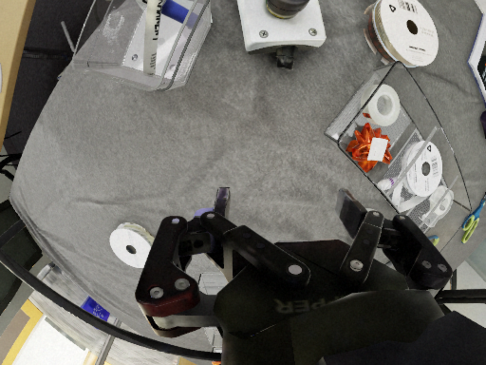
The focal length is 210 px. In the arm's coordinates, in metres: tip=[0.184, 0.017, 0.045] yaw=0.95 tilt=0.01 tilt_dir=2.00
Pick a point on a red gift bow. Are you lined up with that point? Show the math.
Red gift bow: pixel (376, 150)
Spot straight below the gripper: (270, 160)
Offset right in the picture: about 0.130 m
Offset up in the picture: about 0.028 m
Picture right, in the arm's axes = (cos(yaw), sin(yaw)) = (cos(0.95), sin(0.95)) = (0.582, 0.813)
Picture up, in the arm's axes = (-sin(yaw), cos(yaw)) = (-0.813, 0.582)
Move = offset right * picture right + offset up * picture up = 0.130 * (0.582, 0.813) + 0.028 * (-0.813, 0.582) = (0.053, 0.122) m
New position = tip + move = (0.184, 0.017) + (0.053, 0.122) = (0.237, 0.139) m
Length of the move = sqrt(0.053^2 + 0.122^2) = 0.133 m
Lined up (within 0.02 m)? 0.133 >= 0.02, so no
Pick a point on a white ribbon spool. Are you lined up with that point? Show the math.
White ribbon spool: pixel (404, 44)
Spot straight below the gripper: (270, 160)
Offset right in the picture: about 0.151 m
Offset up in the picture: about 0.164 m
Picture right, in the arm's axes = (cos(yaw), sin(yaw)) = (cos(0.95), sin(0.95)) = (0.582, 0.813)
Picture up, in the arm's axes = (-sin(yaw), cos(yaw)) = (-0.813, 0.582)
Move = offset right * picture right + offset up * picture up = 0.151 * (0.582, 0.813) + 0.164 * (-0.813, 0.582) = (-0.045, 0.218) m
New position = tip + move = (0.184, 0.017) + (-0.045, 0.218) = (0.139, 0.235) m
Length of the move = sqrt((-0.045)^2 + 0.218^2) = 0.223 m
Lined up (within 0.02 m)? 0.223 >= 0.02, so no
